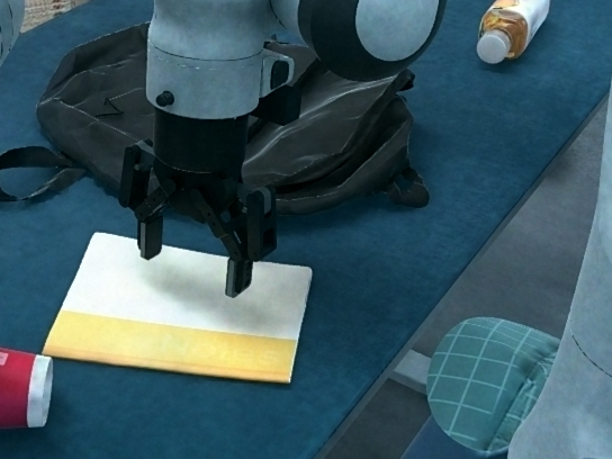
If I drew a straight line from the surface at <523, 29> to the juice bottle seen at <522, 15>, how long would it be? I need it in mm.
~22 mm
Which sits closer to the camera, the surface at <125, 163> or the surface at <523, 29>, in this frame?
The surface at <125, 163>
Which lies at the greater depth: the surface at <72, 170> or the juice bottle seen at <522, 15>?
The juice bottle seen at <522, 15>
What depth would a depth sensor at the camera report for the surface at <318, 88>? I need it in mm.
~1113 mm
how much further back is the surface at <92, 65> compared to the surface at <244, 231>
I need it in mm.
~365 mm
Roughly how far is the surface at <244, 231> from the surface at <125, 163> in the actual scene? I need it in mm.
~118 mm
Tell me how far into the scene the surface at <270, 136> sits, measured from the camera. I need it in mm.
~1037 mm
